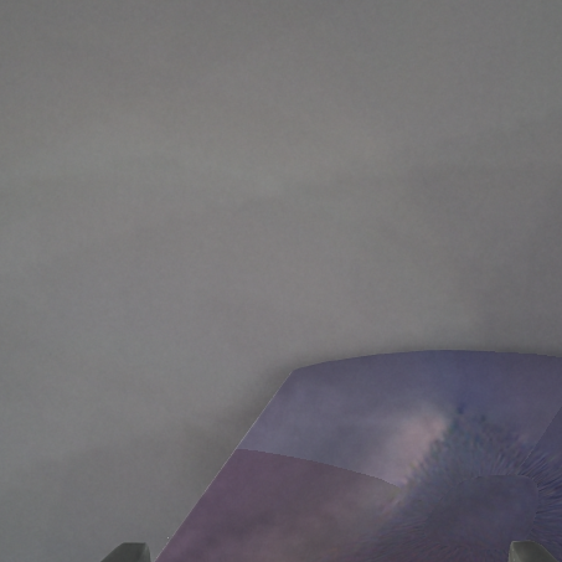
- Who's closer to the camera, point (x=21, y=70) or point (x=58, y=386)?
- point (x=21, y=70)
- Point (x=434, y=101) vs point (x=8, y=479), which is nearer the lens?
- point (x=434, y=101)
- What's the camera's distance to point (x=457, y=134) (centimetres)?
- around 7.0 cm
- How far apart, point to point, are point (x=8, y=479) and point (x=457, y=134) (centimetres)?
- around 8.4 cm
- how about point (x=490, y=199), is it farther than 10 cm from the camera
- no
